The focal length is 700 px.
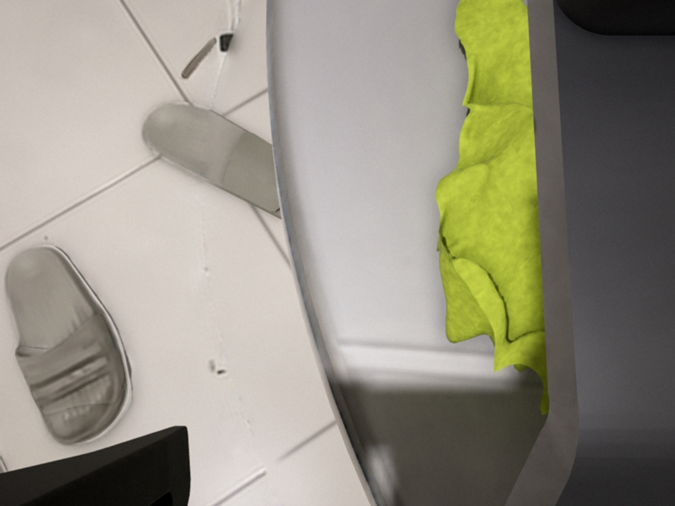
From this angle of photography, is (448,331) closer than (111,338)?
Yes

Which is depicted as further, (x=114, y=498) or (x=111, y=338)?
(x=111, y=338)

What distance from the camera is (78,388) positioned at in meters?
0.88

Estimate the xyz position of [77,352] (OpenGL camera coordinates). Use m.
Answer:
(-0.333, -0.127, -0.898)

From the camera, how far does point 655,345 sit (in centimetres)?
2.3

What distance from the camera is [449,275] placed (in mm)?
218

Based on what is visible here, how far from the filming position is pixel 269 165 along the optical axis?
0.97m

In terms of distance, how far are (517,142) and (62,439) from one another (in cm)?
83.7

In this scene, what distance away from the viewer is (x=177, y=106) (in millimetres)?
1025

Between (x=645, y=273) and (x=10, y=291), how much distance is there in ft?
3.40

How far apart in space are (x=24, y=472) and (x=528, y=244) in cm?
16.8

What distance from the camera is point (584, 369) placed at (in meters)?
0.02

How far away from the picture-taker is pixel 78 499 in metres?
0.09

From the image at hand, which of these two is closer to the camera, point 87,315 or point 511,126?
point 511,126

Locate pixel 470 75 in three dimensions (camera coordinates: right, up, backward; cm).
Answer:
(4.7, 6.2, -24.4)

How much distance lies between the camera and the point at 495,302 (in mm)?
204

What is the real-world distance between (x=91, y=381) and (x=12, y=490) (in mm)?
868
